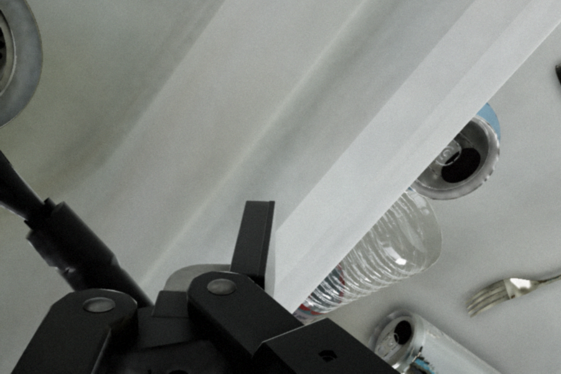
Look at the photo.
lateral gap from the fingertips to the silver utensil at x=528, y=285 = Right 148 mm.
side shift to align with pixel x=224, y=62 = Left 70 mm.
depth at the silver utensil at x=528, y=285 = 567 mm.
